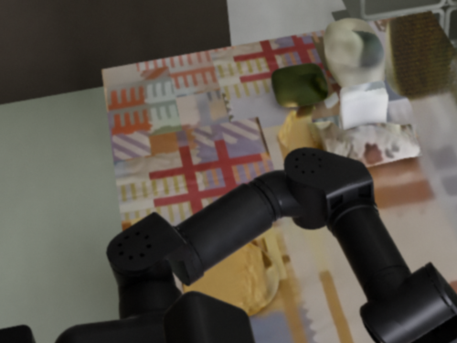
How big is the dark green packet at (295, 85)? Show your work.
True size ≈ 13.2 cm
Opposite edges: (273, 89), (326, 80)
Size in the image = √((326 − 273)² + (89 − 80)²) = 54 px
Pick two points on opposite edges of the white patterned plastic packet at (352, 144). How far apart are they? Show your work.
True size ≈ 23.6 cm
Opposite edges: (315, 143), (418, 146)
Size in the image = √((418 − 315)² + (146 − 143)²) = 103 px
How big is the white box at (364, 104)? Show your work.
True size ≈ 11.2 cm
Opposite edges: (340, 109), (388, 100)
Size in the image = √((388 − 340)² + (109 − 100)²) = 49 px
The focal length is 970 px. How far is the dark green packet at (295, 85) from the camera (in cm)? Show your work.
Depth = focal length × true size / size in the image = 970 × 13.2 / 54 = 237.1 cm
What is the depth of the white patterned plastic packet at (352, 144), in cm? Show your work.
Depth = focal length × true size / size in the image = 970 × 23.6 / 103 = 222.3 cm
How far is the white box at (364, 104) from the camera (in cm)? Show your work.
Depth = focal length × true size / size in the image = 970 × 11.2 / 49 = 221.7 cm
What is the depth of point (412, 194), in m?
2.166
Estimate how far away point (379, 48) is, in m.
2.381
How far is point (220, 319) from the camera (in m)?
1.237
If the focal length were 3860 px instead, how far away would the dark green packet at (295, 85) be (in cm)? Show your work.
Depth = focal length × true size / size in the image = 3860 × 13.2 / 54 = 943.6 cm
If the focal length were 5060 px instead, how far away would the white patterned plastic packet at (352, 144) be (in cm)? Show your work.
Depth = focal length × true size / size in the image = 5060 × 23.6 / 103 = 1159.4 cm
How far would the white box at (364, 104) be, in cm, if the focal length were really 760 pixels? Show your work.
Depth = focal length × true size / size in the image = 760 × 11.2 / 49 = 173.7 cm
